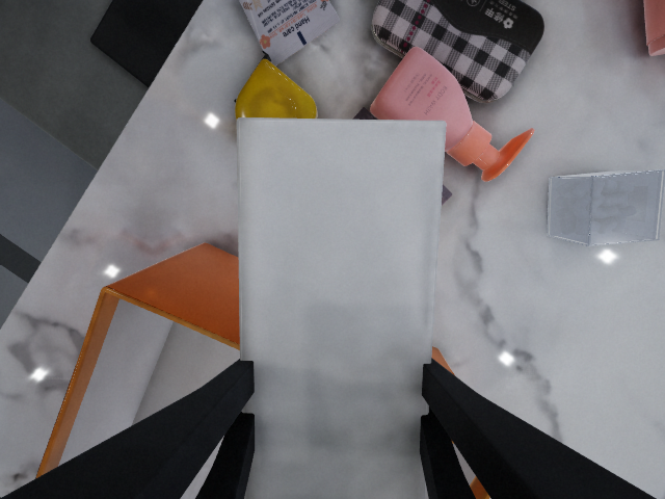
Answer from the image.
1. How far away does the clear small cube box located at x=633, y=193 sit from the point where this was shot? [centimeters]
Its depth is about 20.1 centimeters.
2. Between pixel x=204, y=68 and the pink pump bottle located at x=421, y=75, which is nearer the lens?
The pink pump bottle located at x=421, y=75 is the nearer one.
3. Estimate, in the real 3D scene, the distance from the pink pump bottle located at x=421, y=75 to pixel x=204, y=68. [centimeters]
Roughly 14.8 centimeters in a straight line.
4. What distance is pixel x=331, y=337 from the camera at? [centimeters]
That's 9.4 centimeters.
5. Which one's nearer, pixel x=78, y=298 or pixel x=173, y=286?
Pixel x=173, y=286 is nearer the lens.
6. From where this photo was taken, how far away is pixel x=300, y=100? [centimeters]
It's roughly 21.6 centimeters from the lens.
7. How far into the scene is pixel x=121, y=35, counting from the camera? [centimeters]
39.0 centimeters from the camera.
